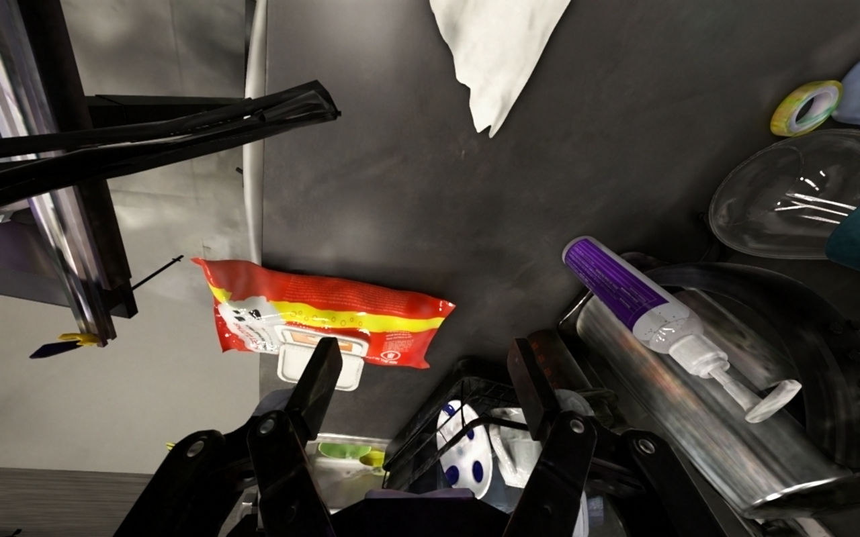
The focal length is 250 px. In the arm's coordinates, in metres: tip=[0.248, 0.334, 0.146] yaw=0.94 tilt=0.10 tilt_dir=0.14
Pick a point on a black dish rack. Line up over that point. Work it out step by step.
Black dish rack: pixel (449, 444)
Going straight down, the gripper lands at: (417, 211)
Gap right in the image ≈ 0.033 m
Gap up in the image ≈ -0.300 m
Image right, in the arm's axes = (cos(yaw), sin(yaw)) = (cos(0.94), sin(0.94)) = (0.590, 0.808)
Image up, in the arm's axes = (-sin(yaw), cos(yaw)) = (-0.808, 0.590)
Move = gap right × image right + gap up × image up = 0.033 × (0.590, 0.808) + (-0.300) × (-0.808, 0.590) = (0.262, -0.150) m
New position = tip + move = (0.248, 0.334) + (0.262, -0.150) = (0.510, 0.184) m
Length of the move = √(0.262² + (-0.150)²) = 0.302 m
Lined up to begin with (within 0.02 m)? 0.302 ≥ 0.02, so no
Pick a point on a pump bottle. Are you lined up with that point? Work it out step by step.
Pump bottle: pixel (678, 333)
Going straight down, the gripper lands at: (417, 211)
Gap right in the image ≈ 0.203 m
Gap up in the image ≈ -0.051 m
Image right, in the arm's axes = (cos(yaw), sin(yaw)) = (cos(0.94), sin(0.94)) = (0.590, 0.808)
Image up, in the arm's axes = (-sin(yaw), cos(yaw)) = (-0.808, 0.590)
Move = gap right × image right + gap up × image up = 0.203 × (0.590, 0.808) + (-0.051) × (-0.808, 0.590) = (0.161, 0.134) m
New position = tip + move = (0.248, 0.334) + (0.161, 0.134) = (0.409, 0.468) m
Length of the move = √(0.161² + 0.134²) = 0.209 m
Lined up (within 0.02 m)? 0.209 ≥ 0.02, so no
